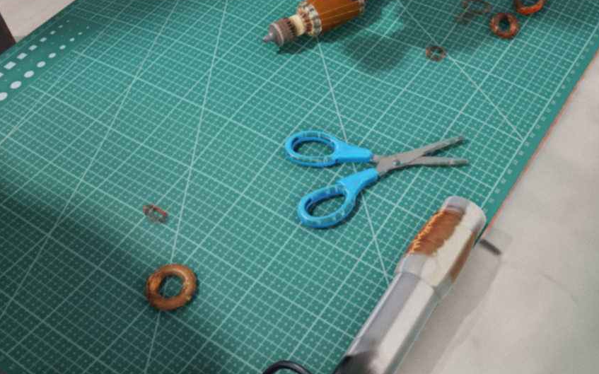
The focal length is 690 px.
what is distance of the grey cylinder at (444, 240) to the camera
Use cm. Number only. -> 44.5
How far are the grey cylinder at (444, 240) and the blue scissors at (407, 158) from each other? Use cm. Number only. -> 9.7
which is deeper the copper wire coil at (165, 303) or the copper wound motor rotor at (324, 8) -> copper wound motor rotor
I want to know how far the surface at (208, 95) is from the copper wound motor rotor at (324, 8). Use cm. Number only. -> 12.6
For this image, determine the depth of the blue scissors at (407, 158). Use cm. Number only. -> 52.3
